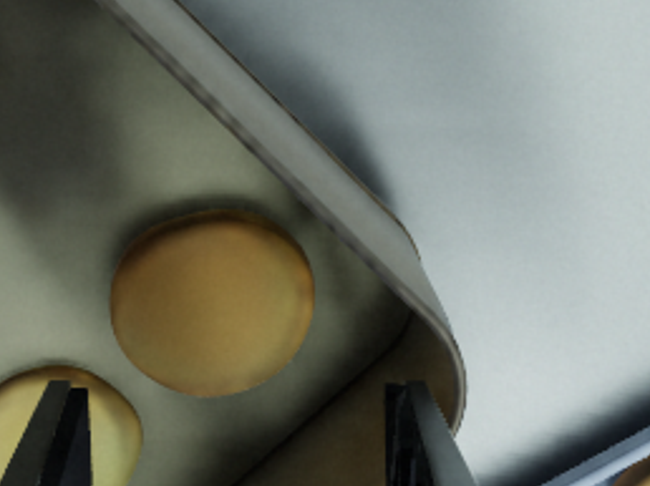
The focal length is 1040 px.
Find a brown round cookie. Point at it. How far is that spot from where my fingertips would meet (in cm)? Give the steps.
Where the fingertips would meet: pixel (236, 435), depth ≈ 18.0 cm
Brown round cookie: pixel (258, 285), depth ≈ 21.9 cm
Forward = object depth - fingertip depth = 21.9 - 18.0 = 3.9 cm
Right of the fingertips ≈ 0.5 cm
Down from the fingertips ≈ -2.4 cm
Straight-line distance = √(forward² + right² + down²) = √(3.9² + 0.5² + (-2.4)²) = 4.6 cm
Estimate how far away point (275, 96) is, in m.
0.219
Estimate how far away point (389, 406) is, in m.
0.172
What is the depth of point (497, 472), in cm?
25.0
